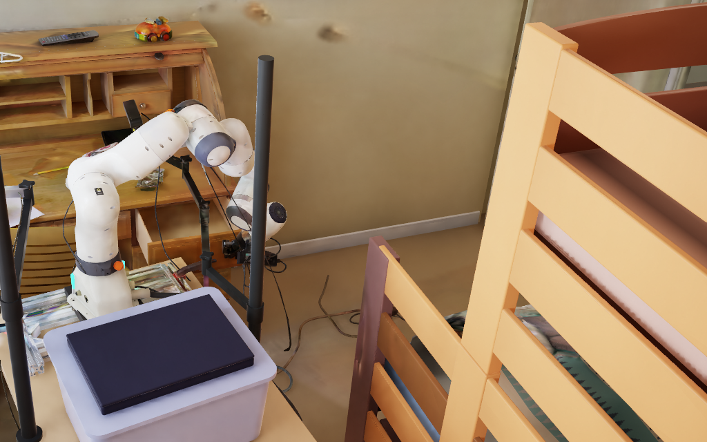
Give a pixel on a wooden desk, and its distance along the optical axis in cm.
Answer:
(90, 67), 299.1 cm

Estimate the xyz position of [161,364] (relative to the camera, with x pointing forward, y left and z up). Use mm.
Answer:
(1977, 433, -324)

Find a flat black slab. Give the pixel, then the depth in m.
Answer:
(130, 357), 1.990 m

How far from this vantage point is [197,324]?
210.3cm

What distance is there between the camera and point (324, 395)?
3371 mm

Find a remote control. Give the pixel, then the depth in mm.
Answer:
[65,39], 2990 mm

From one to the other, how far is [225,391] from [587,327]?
81.0cm

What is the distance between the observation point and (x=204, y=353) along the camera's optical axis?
2019 mm

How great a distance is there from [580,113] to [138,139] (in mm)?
1172

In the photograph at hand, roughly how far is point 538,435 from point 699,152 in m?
0.814

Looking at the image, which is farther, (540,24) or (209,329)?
(209,329)

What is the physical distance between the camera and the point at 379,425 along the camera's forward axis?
8.989 ft

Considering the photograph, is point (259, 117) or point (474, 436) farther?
point (474, 436)

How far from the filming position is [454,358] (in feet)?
7.245

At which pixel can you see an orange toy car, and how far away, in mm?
(152,28), 3077 mm

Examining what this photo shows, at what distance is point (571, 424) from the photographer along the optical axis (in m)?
1.794

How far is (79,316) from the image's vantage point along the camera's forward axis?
239.9cm

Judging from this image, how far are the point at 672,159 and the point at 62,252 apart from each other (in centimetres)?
198.8

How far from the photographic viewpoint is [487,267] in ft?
6.550

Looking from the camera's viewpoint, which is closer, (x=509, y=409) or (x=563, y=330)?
(x=563, y=330)

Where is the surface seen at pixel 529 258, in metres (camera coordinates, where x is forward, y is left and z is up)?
(1.846, -0.370, -0.079)
